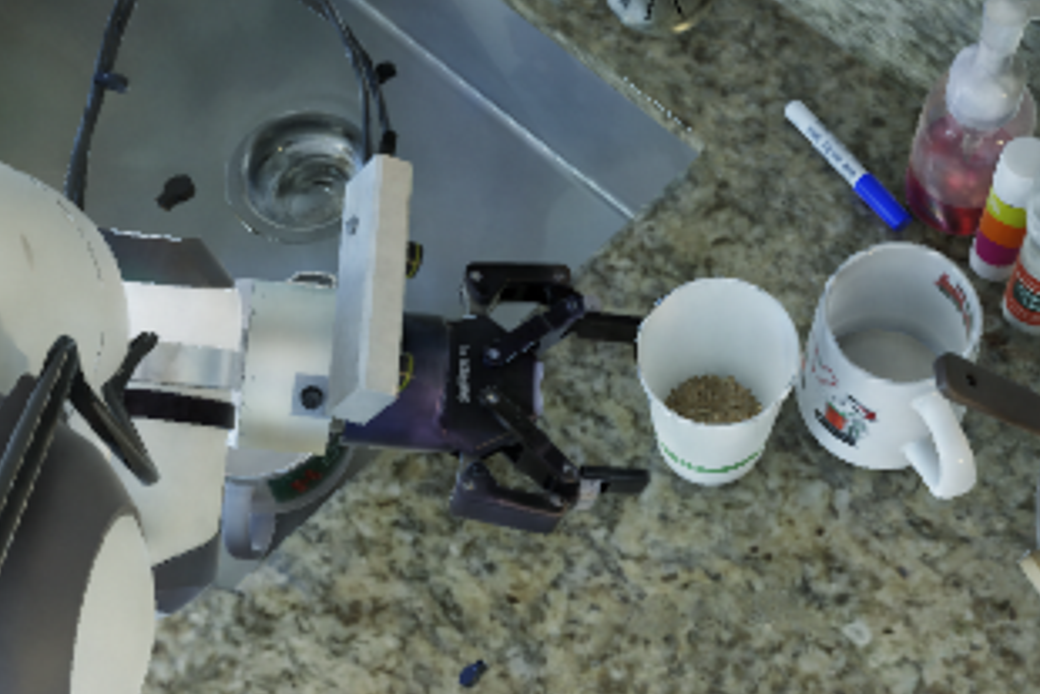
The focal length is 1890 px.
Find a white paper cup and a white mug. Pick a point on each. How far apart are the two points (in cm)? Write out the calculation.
White paper cup: at (686, 347), depth ~ 106.1 cm
White mug: at (897, 320), depth ~ 111.0 cm
Difference in the image plane ~ 12.4 cm
Depth difference = 111.0 - 106.1 = 4.9 cm
Total distance = sqrt(difference in the image plane**2 + depth difference**2) = sqrt(12.4**2 + 4.9**2) = 13.3 cm
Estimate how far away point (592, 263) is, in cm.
114.0
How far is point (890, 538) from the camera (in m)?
1.068
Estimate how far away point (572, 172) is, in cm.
136.5
